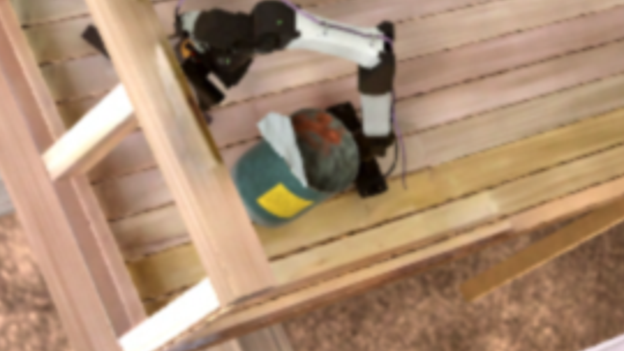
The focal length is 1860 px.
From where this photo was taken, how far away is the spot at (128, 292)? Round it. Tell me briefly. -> Close to 3.3 m.
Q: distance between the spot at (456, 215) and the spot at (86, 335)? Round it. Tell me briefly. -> Roughly 0.9 m.
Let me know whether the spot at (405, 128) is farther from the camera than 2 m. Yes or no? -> yes
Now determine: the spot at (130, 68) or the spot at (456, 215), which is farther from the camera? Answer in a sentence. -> The spot at (456, 215) is the more distant one.
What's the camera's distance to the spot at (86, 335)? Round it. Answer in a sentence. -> The depth is 3.3 m.
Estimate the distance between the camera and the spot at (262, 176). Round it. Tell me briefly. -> Roughly 3.5 m from the viewpoint.
